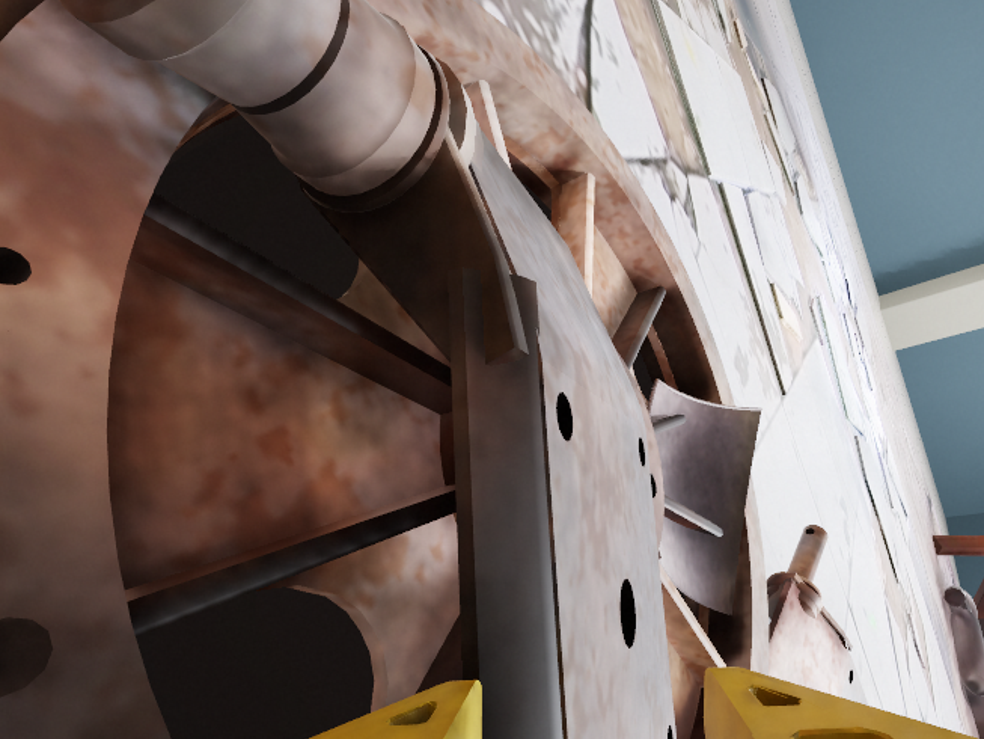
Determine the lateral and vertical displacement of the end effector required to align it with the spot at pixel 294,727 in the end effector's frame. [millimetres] 67 to the left / 38 down
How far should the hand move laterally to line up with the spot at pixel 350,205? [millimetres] 47 to the left
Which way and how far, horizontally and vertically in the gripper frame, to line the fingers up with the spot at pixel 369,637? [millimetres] 49 to the left / 16 down
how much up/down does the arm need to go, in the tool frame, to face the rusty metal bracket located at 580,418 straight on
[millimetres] 31 up
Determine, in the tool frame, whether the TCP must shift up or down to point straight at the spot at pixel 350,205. up
